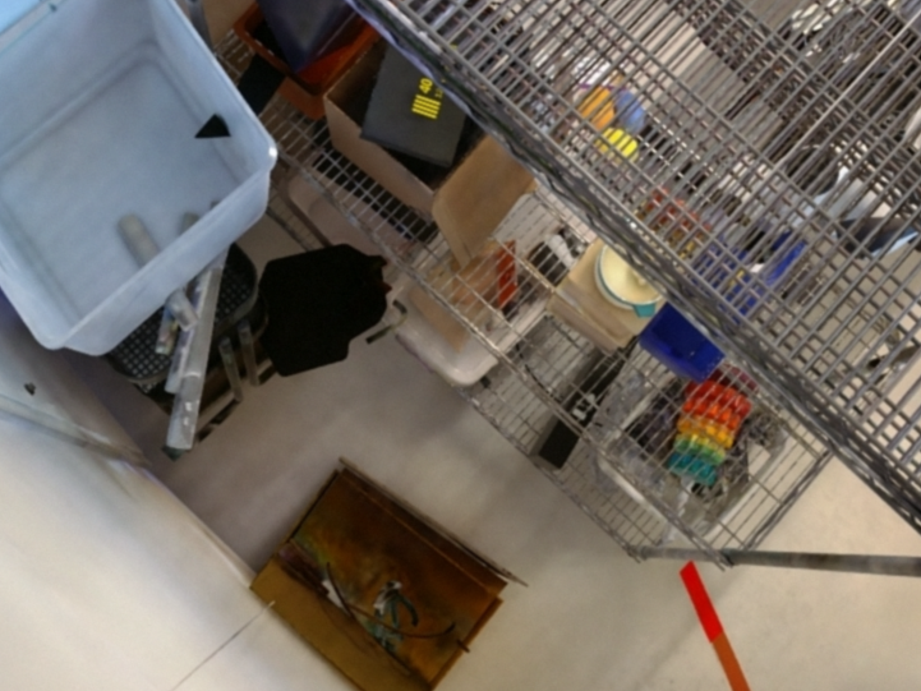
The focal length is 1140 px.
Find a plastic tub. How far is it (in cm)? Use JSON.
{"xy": [49, 189], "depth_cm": 190.8}
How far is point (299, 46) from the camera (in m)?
1.84
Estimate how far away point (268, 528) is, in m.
2.68
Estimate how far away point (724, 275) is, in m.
2.12
